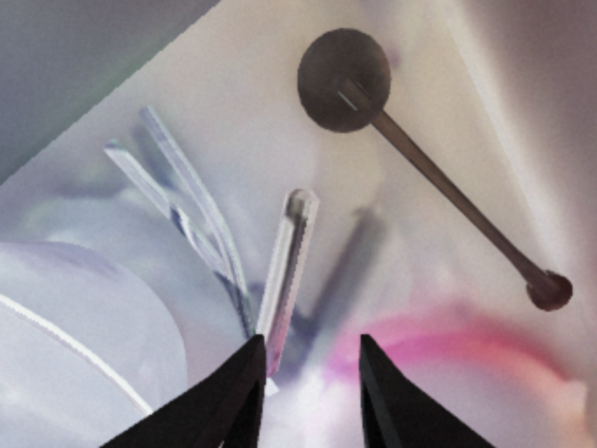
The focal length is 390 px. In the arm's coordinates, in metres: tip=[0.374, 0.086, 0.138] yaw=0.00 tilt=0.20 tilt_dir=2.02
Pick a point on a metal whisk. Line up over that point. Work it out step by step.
Metal whisk: pixel (305, 200)
Going straight down, the gripper lands at: (338, 244)
Gap right in the picture ≈ -0.017 m
Gap up in the picture ≈ 0.031 m
Picture right, in the arm's axes = (cos(yaw), sin(yaw)) = (cos(0.00), sin(0.00)) = (1.000, 0.000)
Picture up, in the arm's axes = (-sin(yaw), cos(yaw)) = (0.000, 1.000)
Move = gap right × picture right + gap up × picture up = -0.017 × (1.000, 0.000) + 0.031 × (0.000, 1.000) = (-0.017, 0.031) m
New position = tip + move = (0.374, 0.086) + (-0.017, 0.031) = (0.357, 0.117) m
Distance to move = √((-0.017)² + 0.031²) = 0.035 m
Already lined up (within 0.02 m)? 0.035 ≥ 0.02, so no
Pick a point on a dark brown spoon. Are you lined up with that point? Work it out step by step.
Dark brown spoon: pixel (342, 102)
Going straight down, the gripper lands at: (338, 244)
Gap right in the picture ≈ 0.002 m
Gap up in the picture ≈ 0.081 m
Picture right, in the arm's axes = (cos(yaw), sin(yaw)) = (cos(0.00), sin(0.00)) = (1.000, 0.000)
Picture up, in the arm's axes = (-sin(yaw), cos(yaw)) = (0.000, 1.000)
Move = gap right × picture right + gap up × picture up = 0.002 × (1.000, 0.000) + 0.081 × (0.000, 1.000) = (0.002, 0.081) m
New position = tip + move = (0.374, 0.086) + (0.002, 0.081) = (0.376, 0.167) m
Distance to move = √(0.002² + 0.081²) = 0.081 m
Lined up (within 0.02 m)? 0.081 ≥ 0.02, so no
